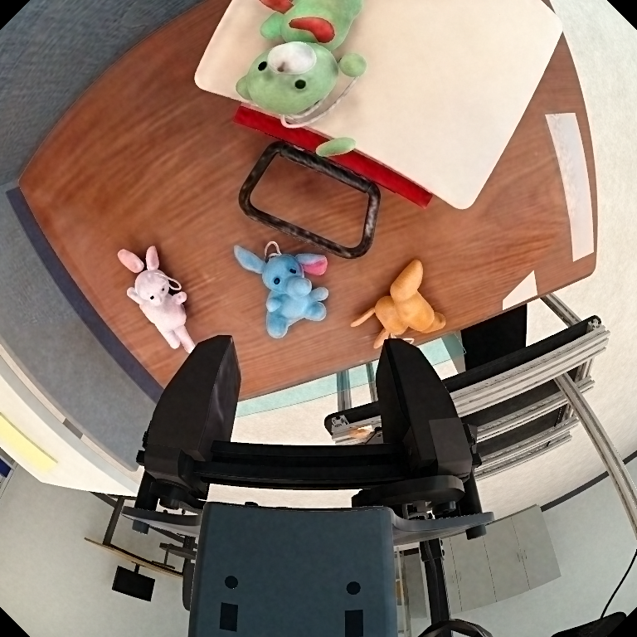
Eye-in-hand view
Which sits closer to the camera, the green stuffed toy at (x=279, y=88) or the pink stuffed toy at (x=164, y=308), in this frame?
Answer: the green stuffed toy
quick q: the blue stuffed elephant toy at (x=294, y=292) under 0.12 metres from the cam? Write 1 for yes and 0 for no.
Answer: 0
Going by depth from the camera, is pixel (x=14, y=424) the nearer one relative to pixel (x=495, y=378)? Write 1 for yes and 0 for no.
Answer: 0
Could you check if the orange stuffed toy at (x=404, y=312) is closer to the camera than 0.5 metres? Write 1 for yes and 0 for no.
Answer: 1
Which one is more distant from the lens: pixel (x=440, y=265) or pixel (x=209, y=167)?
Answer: pixel (x=440, y=265)
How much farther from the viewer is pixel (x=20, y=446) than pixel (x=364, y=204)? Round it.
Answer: 0.22 metres
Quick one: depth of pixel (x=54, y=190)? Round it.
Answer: 0.20 metres
